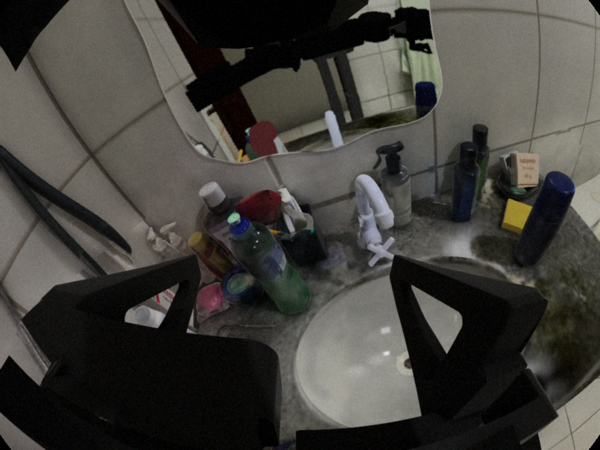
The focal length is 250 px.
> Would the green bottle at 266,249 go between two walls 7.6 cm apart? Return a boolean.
true
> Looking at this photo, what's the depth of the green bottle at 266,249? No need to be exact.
31 cm
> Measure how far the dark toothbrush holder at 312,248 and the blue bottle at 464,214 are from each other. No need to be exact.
29 cm
